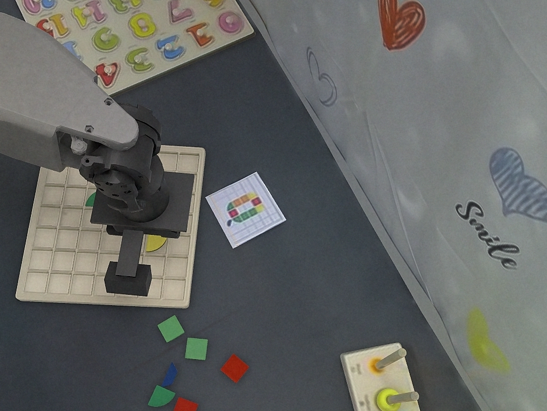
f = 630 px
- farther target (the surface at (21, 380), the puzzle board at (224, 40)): The puzzle board at (224, 40).
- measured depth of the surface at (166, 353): 76.8 cm.
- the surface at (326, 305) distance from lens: 79.6 cm.
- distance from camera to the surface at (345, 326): 78.7 cm.
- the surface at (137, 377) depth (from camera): 75.7 cm.
